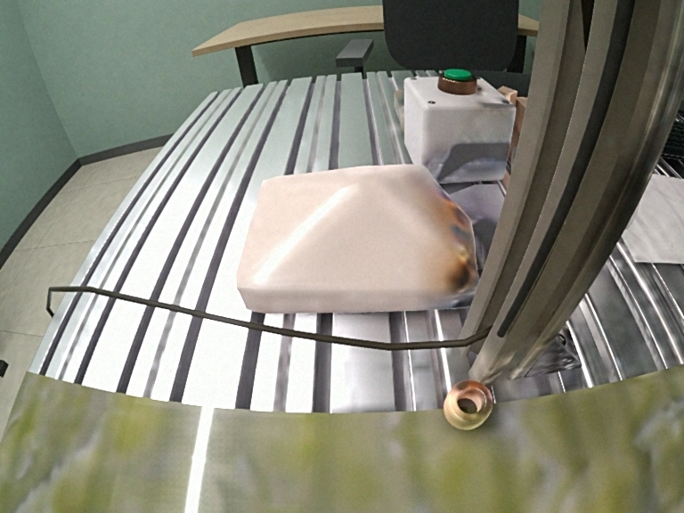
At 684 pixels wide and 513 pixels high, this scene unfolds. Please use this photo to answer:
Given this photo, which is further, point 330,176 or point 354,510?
point 330,176

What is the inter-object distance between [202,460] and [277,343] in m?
0.08

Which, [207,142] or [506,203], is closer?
[506,203]

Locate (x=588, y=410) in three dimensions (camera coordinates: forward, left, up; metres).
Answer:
(0.138, -0.125, -0.078)

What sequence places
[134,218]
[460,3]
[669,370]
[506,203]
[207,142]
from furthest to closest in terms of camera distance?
1. [460,3]
2. [207,142]
3. [134,218]
4. [669,370]
5. [506,203]

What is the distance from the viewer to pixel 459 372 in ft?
0.55

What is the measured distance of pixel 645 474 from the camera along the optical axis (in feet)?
0.34

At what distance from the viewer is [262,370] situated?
0.18 meters

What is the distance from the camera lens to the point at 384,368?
17.3 centimetres

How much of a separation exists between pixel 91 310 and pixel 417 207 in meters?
0.24

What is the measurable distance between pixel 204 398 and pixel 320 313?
0.282 ft

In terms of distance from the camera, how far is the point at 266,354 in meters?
0.18

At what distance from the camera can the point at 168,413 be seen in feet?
0.53

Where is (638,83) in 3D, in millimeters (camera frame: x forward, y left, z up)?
(49, -62, 36)

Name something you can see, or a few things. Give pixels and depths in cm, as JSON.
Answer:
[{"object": "copper ring", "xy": [484, 410], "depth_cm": 13.8}]

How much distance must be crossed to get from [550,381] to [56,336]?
0.34 metres

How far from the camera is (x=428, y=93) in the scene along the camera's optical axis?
9.77 inches

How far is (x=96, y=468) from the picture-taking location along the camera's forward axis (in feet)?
0.44
